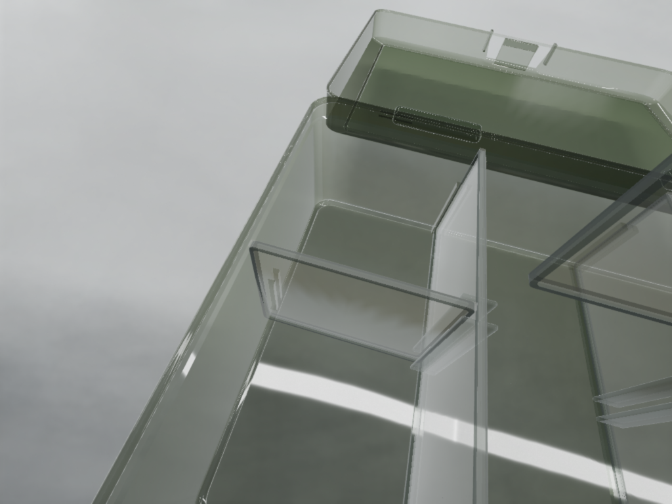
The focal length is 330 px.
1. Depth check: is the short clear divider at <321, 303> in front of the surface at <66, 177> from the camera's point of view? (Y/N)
Y
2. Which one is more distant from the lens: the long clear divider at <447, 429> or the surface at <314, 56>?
the surface at <314, 56>
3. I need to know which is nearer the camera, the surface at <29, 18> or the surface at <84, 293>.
the surface at <84, 293>
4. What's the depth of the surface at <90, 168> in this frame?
around 13.6 cm
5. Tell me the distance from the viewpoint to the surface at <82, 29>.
around 19.7 cm
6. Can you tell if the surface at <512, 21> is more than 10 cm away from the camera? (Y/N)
Y
